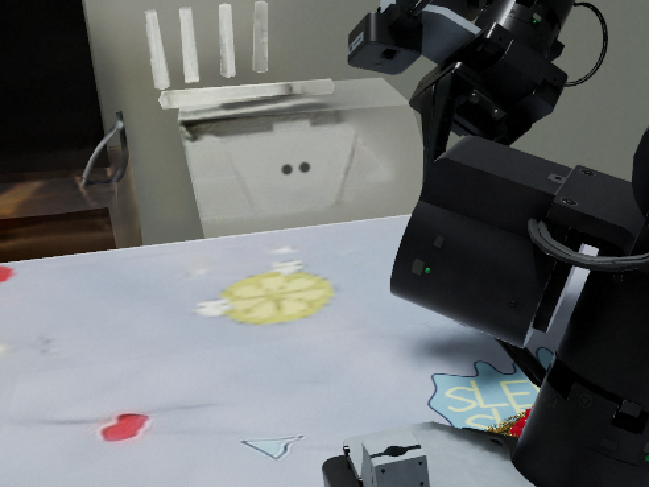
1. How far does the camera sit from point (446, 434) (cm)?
39.4 cm.
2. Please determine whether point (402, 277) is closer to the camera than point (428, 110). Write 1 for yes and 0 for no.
1
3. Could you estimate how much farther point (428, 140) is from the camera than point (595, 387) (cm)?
27.9 cm.
